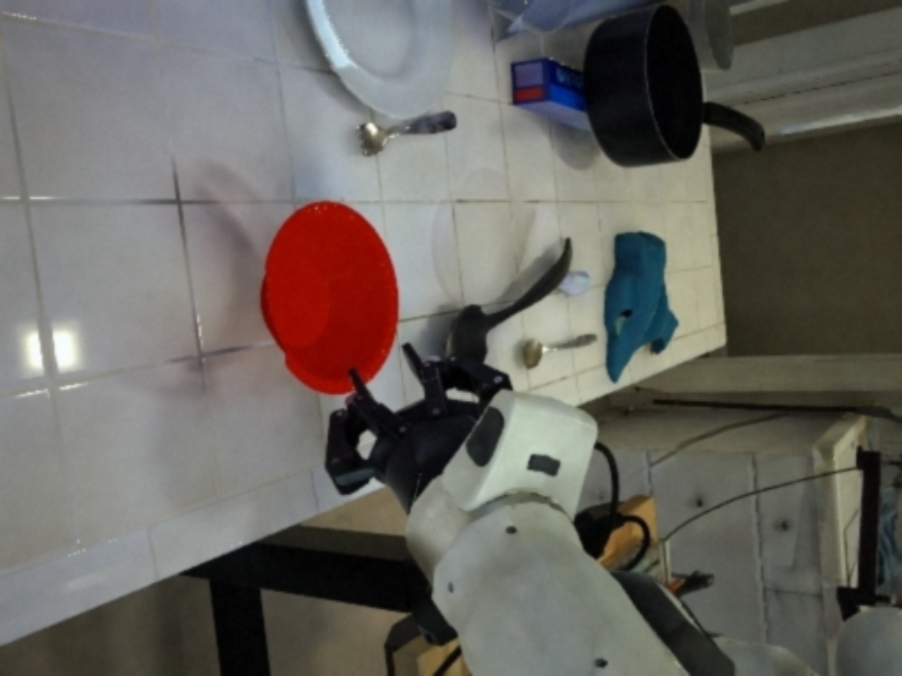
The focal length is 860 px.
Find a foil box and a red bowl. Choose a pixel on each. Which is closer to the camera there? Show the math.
Foil box: pixel (552, 76), depth ~ 95.7 cm
Red bowl: pixel (325, 315), depth ~ 72.0 cm
Comparison: 72.0 < 95.7
Answer: red bowl
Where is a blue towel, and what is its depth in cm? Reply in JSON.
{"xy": [636, 284], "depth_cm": 115.3}
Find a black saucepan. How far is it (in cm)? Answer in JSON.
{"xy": [624, 113], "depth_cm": 97.8}
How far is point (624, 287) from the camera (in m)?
1.15
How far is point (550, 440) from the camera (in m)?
0.47
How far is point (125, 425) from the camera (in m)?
0.57
